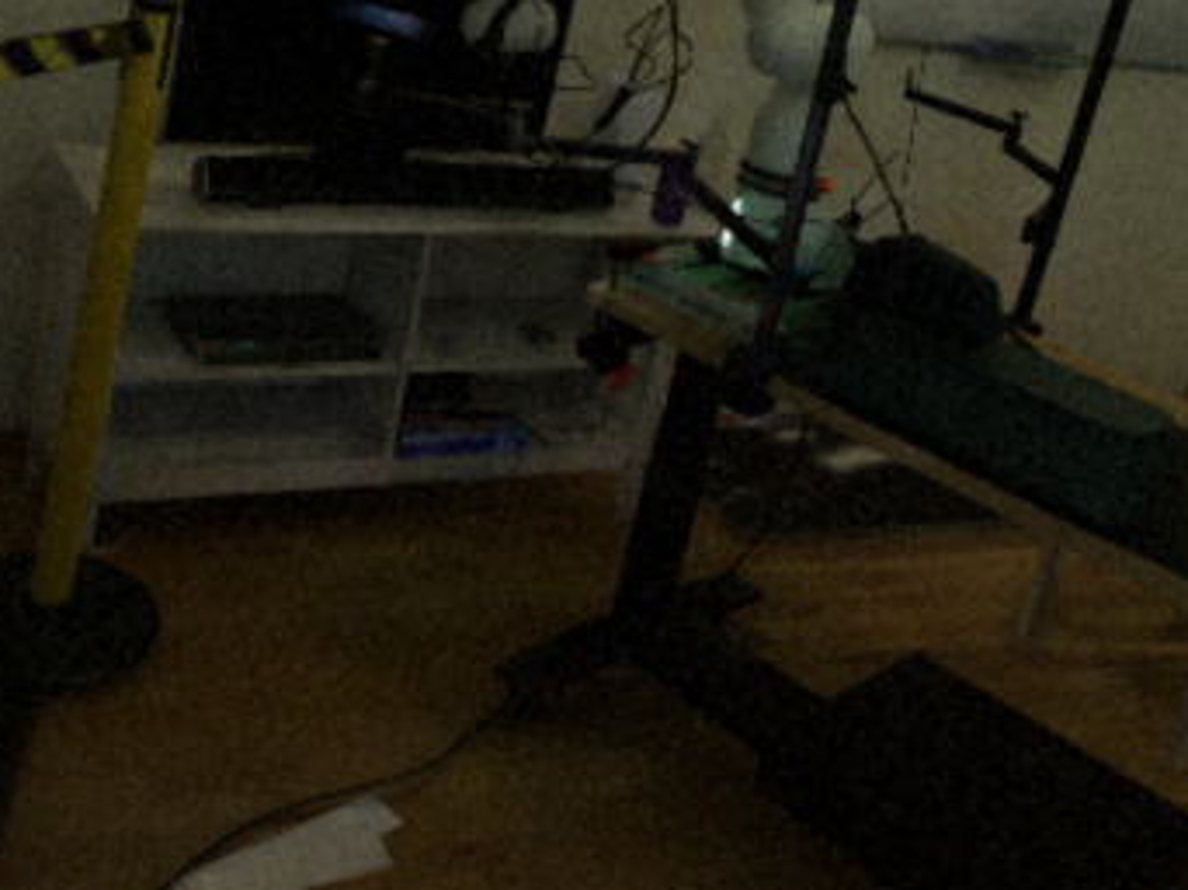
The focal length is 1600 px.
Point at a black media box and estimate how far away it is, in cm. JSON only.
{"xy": [276, 314], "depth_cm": 291.5}
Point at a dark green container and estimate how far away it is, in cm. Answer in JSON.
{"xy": [1089, 471], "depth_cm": 184.3}
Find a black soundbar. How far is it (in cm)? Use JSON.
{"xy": [508, 179], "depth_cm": 290.8}
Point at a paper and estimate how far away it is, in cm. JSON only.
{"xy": [203, 884], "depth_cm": 211.8}
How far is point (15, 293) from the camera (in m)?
2.993
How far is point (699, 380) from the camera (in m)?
2.545
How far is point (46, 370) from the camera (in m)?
2.885
